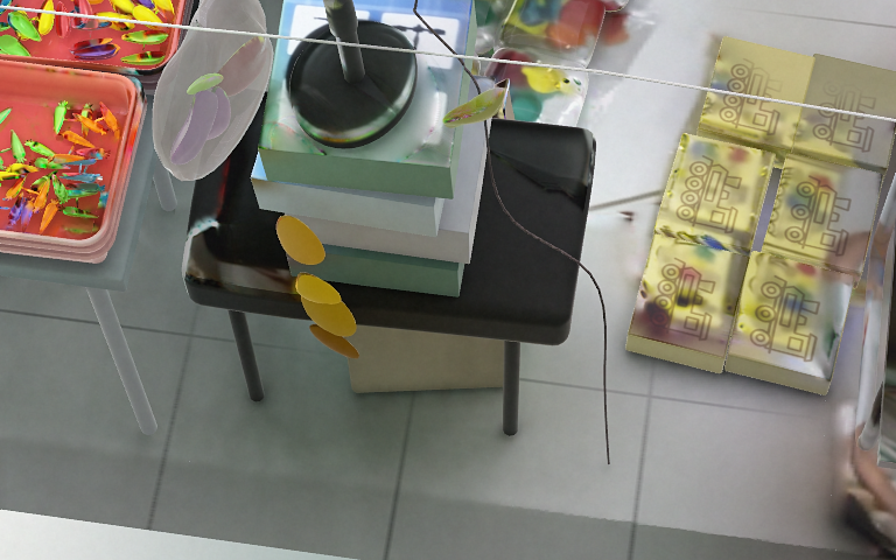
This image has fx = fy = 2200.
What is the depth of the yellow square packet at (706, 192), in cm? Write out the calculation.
True span ≈ 12.9 cm
Endpoints: (667, 182), (762, 206)
Span in pixels = √((762 - 667)² + (206 - 182)²) = 98 px
Depth = focal length × true span / span in pixels = 2200 × 12.9 / 98 = 289.6 cm
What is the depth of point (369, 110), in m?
2.149
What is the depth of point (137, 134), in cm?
236.5
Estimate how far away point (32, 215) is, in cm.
233.9
